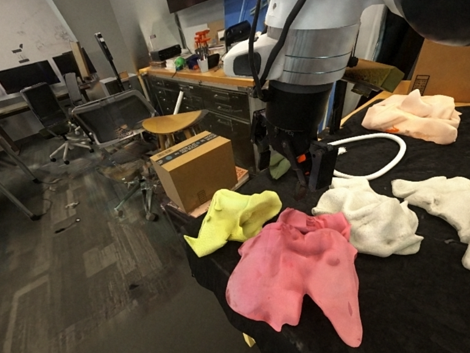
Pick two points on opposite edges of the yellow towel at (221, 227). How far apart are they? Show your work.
Physical span ≈ 18.2 cm
Edges: (196, 253), (255, 193)
Span in the image = √((255 − 196)² + (253 − 193)²) = 84 px
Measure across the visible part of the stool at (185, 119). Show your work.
Physical span ≈ 38.1 cm
Edges: (155, 134), (208, 109)
Span in the image = √((208 − 155)² + (134 − 109)²) = 59 px
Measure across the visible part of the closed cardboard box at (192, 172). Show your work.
Physical span ≈ 38.7 cm
Edges: (163, 187), (233, 154)
Span in the image = √((233 − 163)² + (187 − 154)²) = 77 px
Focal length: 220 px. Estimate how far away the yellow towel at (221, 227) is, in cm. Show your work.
Distance from the camera = focal length × physical span / span in the image = 220 × 18.2 / 84 = 47.7 cm
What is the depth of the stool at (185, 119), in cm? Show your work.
Distance from the camera = focal length × physical span / span in the image = 220 × 38.1 / 59 = 142.1 cm
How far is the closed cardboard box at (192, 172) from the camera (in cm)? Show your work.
Distance from the camera = focal length × physical span / span in the image = 220 × 38.7 / 77 = 110.6 cm
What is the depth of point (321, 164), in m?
0.259
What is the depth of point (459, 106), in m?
0.710
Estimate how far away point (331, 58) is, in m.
0.204
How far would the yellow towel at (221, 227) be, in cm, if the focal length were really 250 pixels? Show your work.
Distance from the camera = focal length × physical span / span in the image = 250 × 18.2 / 84 = 54.2 cm
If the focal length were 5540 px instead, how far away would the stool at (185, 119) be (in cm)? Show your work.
Distance from the camera = focal length × physical span / span in the image = 5540 × 38.1 / 59 = 3577.5 cm
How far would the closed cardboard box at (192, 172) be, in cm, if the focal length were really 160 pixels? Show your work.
Distance from the camera = focal length × physical span / span in the image = 160 × 38.7 / 77 = 80.4 cm
